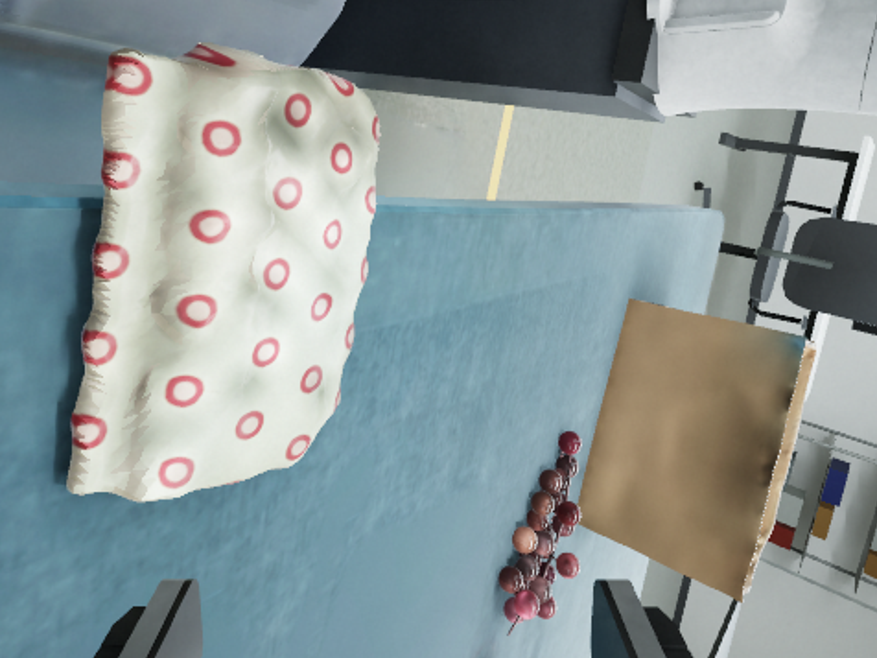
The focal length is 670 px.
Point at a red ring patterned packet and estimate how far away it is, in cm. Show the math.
Position in the image: (223, 218)
Endpoints: (205, 488), (249, 51)
Span in pixels = √((249 - 205)² + (488 - 51)²) = 439 px
Physical span ≈ 14.3 cm
Distance from the camera = focal length · physical span / span in pixels = 670 · 14.3 / 439 = 21.8 cm
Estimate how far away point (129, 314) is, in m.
0.20
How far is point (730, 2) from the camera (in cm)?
47.8
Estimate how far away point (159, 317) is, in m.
0.21
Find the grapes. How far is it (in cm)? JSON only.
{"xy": [531, 599], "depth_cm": 52.9}
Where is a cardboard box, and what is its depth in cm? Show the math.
Position in the image: (675, 435)
Endpoints: (661, 563), (725, 319)
Span in pixels = √((725 - 661)² + (563 - 319)²) = 252 px
Physical span ≈ 23.4 cm
Distance from the camera = focal length · physical span / span in pixels = 670 · 23.4 / 252 = 62.2 cm
